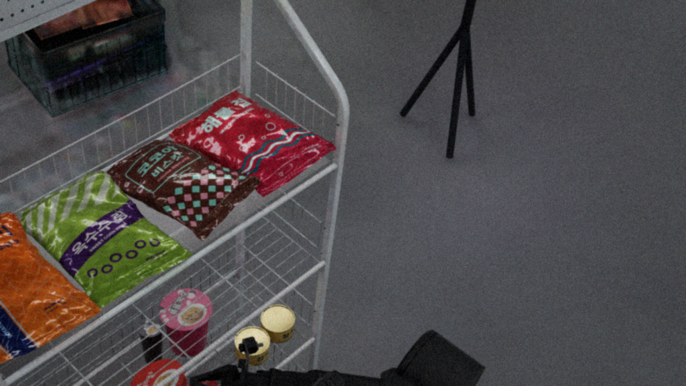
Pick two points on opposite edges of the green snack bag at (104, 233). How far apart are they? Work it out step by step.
True span ≈ 16.1 cm
Edges: (66, 271), (135, 203)
Span in the image = sqrt((135 - 66)^2 + (271 - 203)^2) = 97 px
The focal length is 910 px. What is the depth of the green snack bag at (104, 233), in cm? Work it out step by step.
Depth = focal length * true span / span in the image = 910 * 16.1 / 97 = 151.0 cm
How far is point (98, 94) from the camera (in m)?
2.966
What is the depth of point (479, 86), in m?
3.216
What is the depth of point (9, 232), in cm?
137.9
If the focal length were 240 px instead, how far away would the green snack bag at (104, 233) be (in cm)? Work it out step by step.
Depth = focal length * true span / span in the image = 240 * 16.1 / 97 = 39.8 cm
